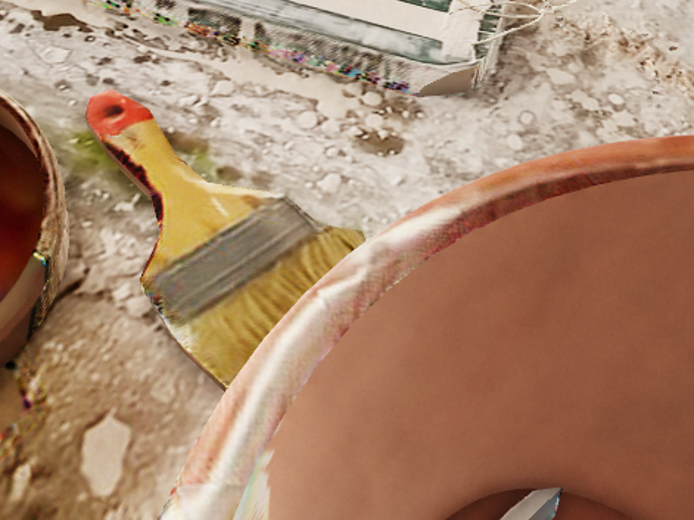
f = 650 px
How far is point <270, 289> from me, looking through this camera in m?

0.328 meters

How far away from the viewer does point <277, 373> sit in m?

0.132 meters

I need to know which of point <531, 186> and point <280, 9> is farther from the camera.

Point <280, 9>

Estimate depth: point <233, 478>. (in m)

0.122 meters

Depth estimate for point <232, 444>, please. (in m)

0.125 meters

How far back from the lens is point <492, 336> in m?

0.211 meters

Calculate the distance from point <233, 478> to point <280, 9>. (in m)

0.370 meters

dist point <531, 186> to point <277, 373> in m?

0.077 meters

